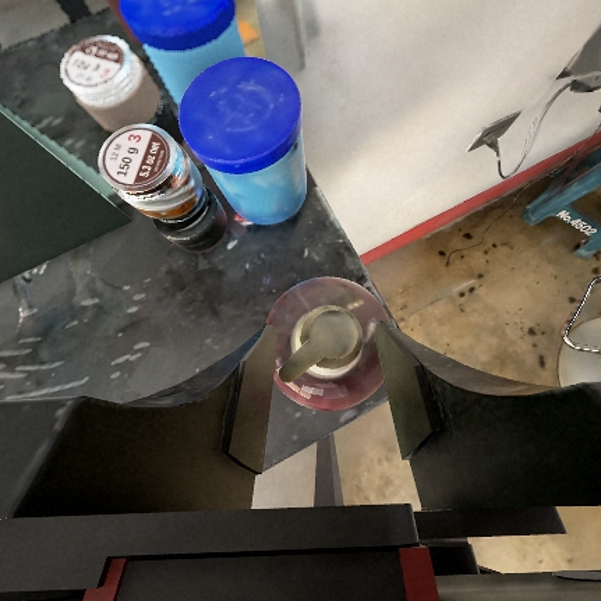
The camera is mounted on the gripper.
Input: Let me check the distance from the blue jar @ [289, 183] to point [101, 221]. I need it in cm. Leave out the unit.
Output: 25
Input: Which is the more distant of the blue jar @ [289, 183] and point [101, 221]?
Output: point [101, 221]
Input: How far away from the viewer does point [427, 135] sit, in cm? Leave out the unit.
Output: 58
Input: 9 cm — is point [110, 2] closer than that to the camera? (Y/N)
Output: N
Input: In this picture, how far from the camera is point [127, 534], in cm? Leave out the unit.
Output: 3
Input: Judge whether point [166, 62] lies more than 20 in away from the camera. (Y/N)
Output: N
